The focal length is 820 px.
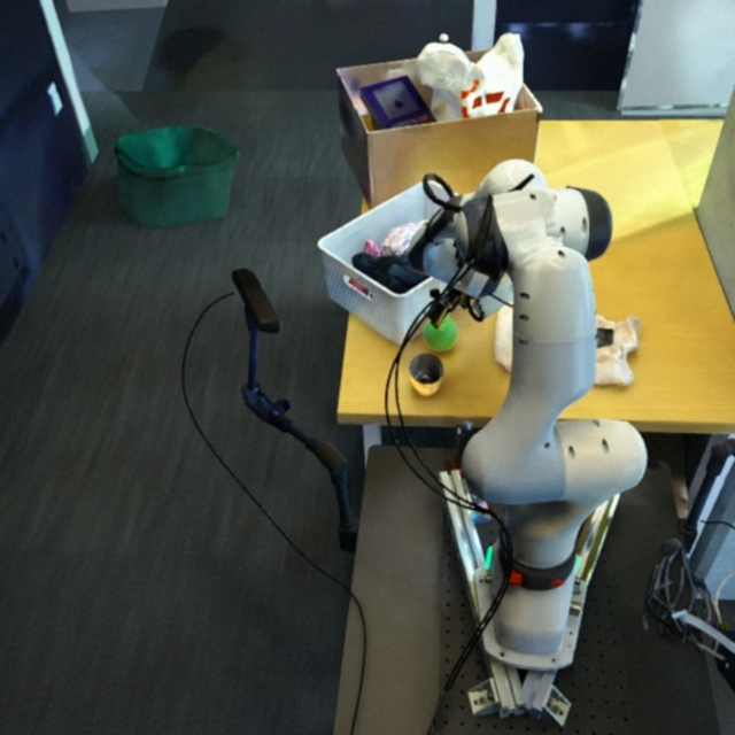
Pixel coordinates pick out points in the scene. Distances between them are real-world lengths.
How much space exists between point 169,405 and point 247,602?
81.7cm

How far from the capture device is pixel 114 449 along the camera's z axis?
267.9 cm

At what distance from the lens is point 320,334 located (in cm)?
303.1

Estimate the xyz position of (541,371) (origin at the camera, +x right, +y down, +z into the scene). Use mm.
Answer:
(227, 5, 1075)

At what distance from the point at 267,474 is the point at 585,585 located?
138.1 cm

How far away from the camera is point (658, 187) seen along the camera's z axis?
233.3 cm

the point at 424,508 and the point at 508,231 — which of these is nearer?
the point at 508,231

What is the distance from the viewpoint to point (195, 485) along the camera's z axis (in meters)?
2.566

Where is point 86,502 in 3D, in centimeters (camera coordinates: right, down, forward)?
(-86.4, 41.5, 253.4)

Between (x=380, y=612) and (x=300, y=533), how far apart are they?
101.1cm

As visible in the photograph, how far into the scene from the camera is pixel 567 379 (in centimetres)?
107.2

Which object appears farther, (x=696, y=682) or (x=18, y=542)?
(x=18, y=542)

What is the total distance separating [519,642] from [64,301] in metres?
2.492

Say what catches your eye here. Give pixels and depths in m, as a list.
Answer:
- metal cup [427,371]: 1.837 m
- green bin [183,172]: 3.366 m

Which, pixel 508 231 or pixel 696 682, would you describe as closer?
pixel 508 231

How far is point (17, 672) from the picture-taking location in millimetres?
2157

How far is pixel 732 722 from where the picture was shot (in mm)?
2004

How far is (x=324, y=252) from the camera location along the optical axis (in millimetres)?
1930
